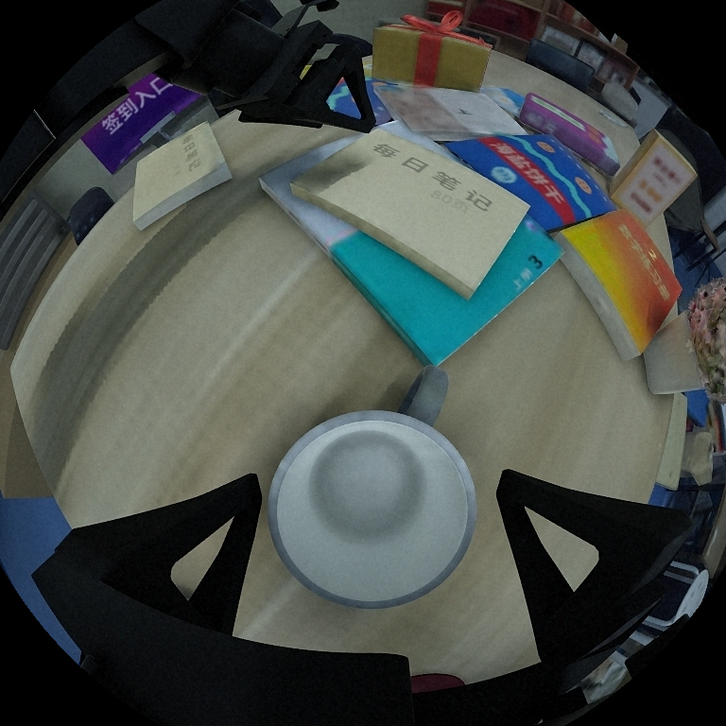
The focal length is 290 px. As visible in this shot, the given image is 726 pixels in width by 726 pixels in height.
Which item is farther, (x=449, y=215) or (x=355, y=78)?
(x=449, y=215)

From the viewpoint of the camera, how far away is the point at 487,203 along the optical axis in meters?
0.219

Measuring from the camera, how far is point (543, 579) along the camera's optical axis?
6.5 centimetres

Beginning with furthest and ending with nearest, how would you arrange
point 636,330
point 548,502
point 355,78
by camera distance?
point 636,330 > point 355,78 > point 548,502

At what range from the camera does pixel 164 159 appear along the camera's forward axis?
0.273 m

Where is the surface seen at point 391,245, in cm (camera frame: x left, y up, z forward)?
(-2.3, 9.4, 21.4)

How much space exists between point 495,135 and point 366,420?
1.414 feet

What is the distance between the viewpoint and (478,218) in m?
0.213

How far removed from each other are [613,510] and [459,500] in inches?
2.53

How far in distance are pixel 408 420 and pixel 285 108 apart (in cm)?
18.9

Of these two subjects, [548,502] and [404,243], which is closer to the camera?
[548,502]

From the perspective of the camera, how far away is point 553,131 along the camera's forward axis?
1.001ft

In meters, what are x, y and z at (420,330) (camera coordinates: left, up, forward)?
(-0.041, 0.023, 0.201)

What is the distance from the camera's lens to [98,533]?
0.034 m

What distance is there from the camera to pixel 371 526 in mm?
164

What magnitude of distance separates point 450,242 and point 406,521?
203mm

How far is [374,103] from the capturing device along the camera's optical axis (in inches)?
11.77
